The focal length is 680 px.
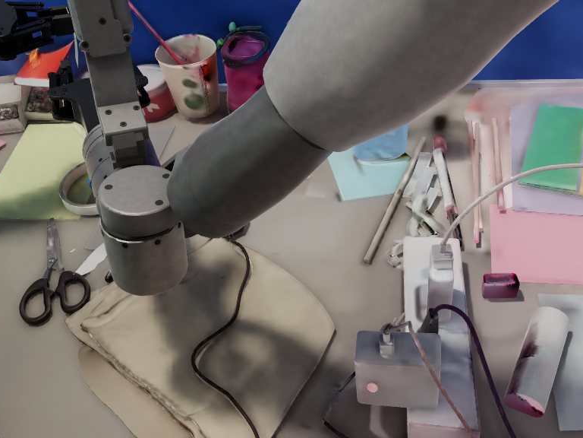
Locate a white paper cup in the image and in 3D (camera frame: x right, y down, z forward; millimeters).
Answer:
[192, 83], at (-119, -163, 816)

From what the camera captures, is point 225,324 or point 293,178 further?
point 225,324

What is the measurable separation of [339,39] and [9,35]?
1.337 ft

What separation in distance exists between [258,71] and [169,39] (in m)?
0.129

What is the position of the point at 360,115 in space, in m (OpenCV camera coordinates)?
(0.037, -0.055, 0.356)

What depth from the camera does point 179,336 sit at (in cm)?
60.5

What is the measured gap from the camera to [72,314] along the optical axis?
64.8cm

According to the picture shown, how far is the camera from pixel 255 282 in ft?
2.097

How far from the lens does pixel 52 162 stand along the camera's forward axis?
82.2 centimetres

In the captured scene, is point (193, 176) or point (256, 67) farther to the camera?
point (256, 67)

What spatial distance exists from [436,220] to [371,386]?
0.792 feet

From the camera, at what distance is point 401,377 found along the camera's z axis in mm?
482

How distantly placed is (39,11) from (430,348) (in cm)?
49.3

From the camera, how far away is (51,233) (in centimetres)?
72.9

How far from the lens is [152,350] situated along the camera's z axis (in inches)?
23.57

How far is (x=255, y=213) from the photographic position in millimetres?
435

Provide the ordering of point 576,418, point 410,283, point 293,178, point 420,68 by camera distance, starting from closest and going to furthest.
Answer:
point 420,68 → point 293,178 → point 576,418 → point 410,283

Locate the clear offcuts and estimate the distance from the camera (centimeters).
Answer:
(420, 188), 71.1 centimeters

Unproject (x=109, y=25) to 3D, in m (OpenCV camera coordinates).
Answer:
(-0.134, -0.142, 0.501)
